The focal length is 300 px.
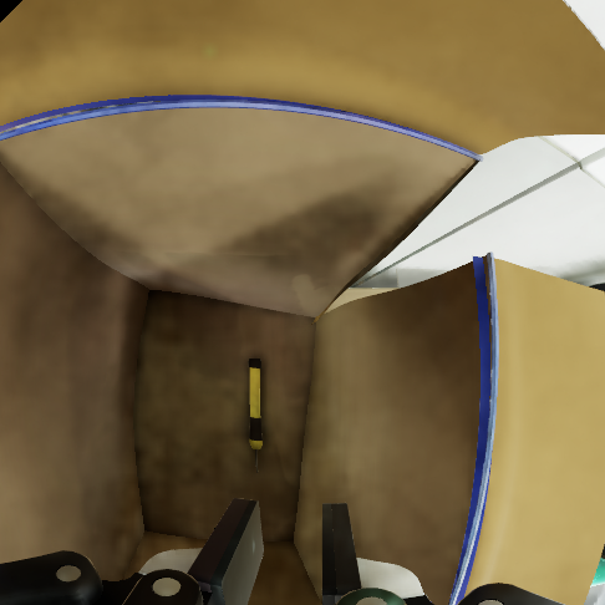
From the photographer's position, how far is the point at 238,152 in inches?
3.11

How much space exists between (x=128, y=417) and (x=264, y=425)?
126mm

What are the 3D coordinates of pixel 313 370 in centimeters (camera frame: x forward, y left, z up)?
(28.1, -1.0, -6.4)

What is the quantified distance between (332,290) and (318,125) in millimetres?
145

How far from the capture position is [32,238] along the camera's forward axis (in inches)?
3.38

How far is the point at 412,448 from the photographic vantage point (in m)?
0.107

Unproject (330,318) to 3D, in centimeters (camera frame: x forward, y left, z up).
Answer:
(24.5, -2.3, -1.3)

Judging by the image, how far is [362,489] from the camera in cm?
14.7

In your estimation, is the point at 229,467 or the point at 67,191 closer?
the point at 67,191

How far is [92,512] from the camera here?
4.89 inches

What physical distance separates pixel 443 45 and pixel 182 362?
278mm

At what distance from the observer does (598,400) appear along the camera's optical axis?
0.209 ft

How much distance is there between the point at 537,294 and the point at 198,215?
12.1 centimetres

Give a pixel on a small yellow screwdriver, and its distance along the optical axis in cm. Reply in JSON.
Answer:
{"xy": [255, 407], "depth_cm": 25.4}

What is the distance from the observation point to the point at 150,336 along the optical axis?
25.2 centimetres

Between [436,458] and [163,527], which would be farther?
[163,527]

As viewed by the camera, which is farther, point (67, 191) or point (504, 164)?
point (504, 164)

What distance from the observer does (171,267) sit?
16.3 centimetres
